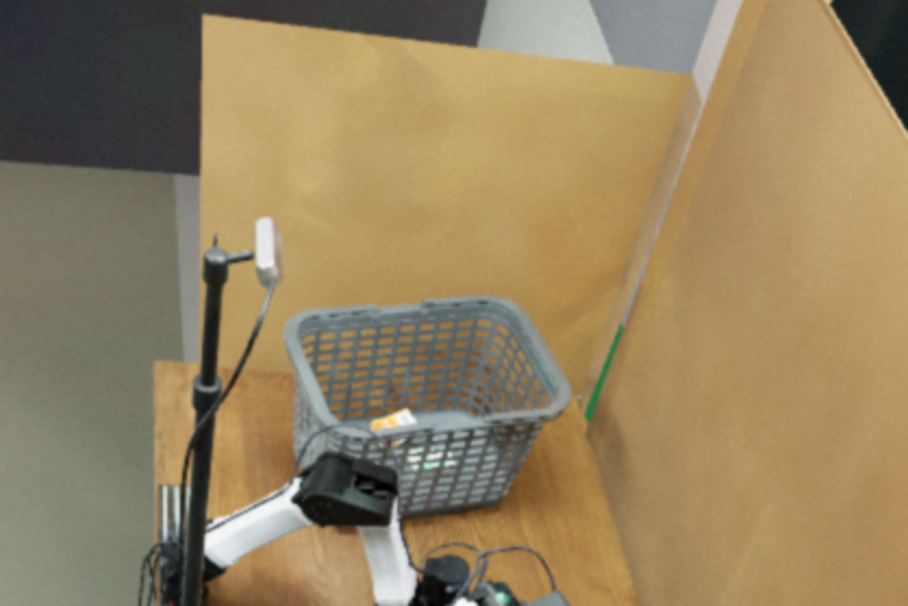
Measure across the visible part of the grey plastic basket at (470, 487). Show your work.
True size ≈ 46.5 cm
Opposite edges: (293, 420), (570, 395)
Size in pixels = √((570 − 293)² + (420 − 395)²) = 278 px
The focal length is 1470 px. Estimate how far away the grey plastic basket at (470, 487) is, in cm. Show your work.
Distance = focal length × true size / size in pixels = 1470 × 46.5 / 278 = 245.9 cm
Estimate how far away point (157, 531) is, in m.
2.42
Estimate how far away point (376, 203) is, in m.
2.48
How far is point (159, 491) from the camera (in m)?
2.45
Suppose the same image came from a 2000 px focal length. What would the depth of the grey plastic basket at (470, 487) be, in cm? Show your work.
Distance = focal length × true size / size in pixels = 2000 × 46.5 / 278 = 334.5 cm
